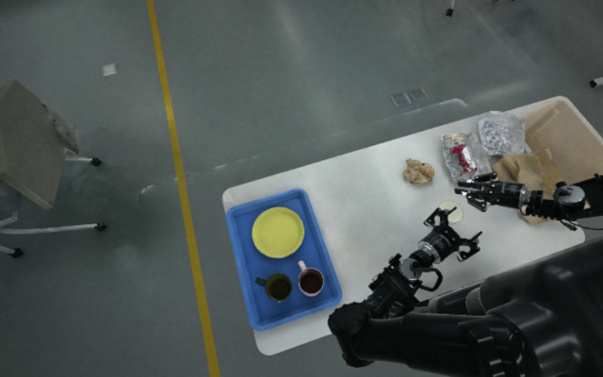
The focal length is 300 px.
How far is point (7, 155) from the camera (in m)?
1.296
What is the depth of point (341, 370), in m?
1.550
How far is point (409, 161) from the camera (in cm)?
113.3
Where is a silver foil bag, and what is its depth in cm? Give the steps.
Pixel: (495, 135)
Edges: (502, 112), (502, 157)
Apparent size = 157 − 112 = 45 px
True size ≈ 18.2 cm
Distance = focal length × true size ÷ apparent size = 300 × 18.2 ÷ 45 = 121.3 cm
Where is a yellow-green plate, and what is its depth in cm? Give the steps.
Pixel: (271, 228)
Edges: (252, 232), (304, 232)
Apparent size = 304 − 252 = 52 px
True size ≈ 18.4 cm
Distance = focal length × true size ÷ apparent size = 300 × 18.4 ÷ 52 = 106.2 cm
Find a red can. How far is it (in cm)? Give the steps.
Pixel: (463, 161)
Edges: (456, 146), (470, 176)
Apparent size = √((470 − 456)² + (176 − 146)²) = 33 px
True size ≈ 12.6 cm
Distance = focal length × true size ÷ apparent size = 300 × 12.6 ÷ 33 = 114.5 cm
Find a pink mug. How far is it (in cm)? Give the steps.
Pixel: (310, 286)
Edges: (311, 267), (311, 295)
Apparent size = 295 − 267 = 28 px
True size ≈ 8.7 cm
Distance = focal length × true size ÷ apparent size = 300 × 8.7 ÷ 28 = 93.2 cm
